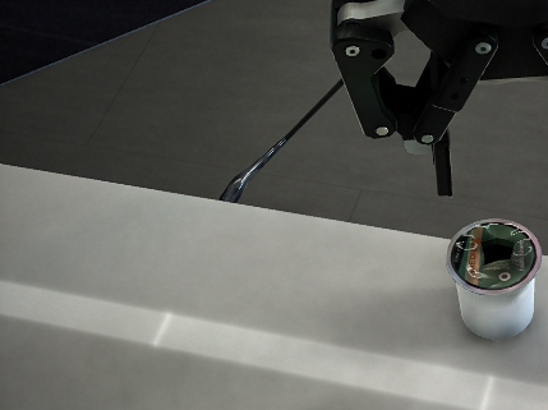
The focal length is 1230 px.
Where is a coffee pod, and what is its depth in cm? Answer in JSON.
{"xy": [482, 267], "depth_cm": 59.1}
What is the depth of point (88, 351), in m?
0.64
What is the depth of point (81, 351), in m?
0.64
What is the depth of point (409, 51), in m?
2.02
